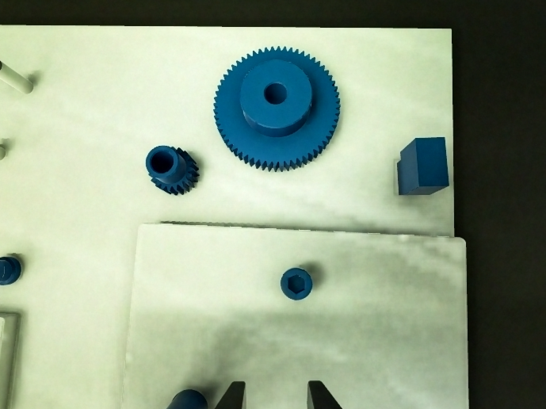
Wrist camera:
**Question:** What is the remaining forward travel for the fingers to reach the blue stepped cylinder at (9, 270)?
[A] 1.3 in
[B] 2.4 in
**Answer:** [B]

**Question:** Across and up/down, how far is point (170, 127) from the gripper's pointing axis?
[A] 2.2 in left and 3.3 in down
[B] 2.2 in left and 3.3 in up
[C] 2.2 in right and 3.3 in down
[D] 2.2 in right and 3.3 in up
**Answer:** [B]

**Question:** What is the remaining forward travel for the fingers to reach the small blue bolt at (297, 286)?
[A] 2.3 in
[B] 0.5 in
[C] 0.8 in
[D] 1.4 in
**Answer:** [D]

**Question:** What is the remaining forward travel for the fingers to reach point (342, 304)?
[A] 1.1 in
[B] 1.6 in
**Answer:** [B]

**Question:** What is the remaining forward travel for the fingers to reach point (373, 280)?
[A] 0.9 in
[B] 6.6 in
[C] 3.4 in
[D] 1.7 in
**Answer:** [D]

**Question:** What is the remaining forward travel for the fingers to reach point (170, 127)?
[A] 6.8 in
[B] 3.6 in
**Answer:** [B]

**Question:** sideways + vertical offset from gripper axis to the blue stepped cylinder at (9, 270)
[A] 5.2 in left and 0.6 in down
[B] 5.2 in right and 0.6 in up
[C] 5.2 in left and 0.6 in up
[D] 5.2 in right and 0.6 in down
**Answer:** [C]

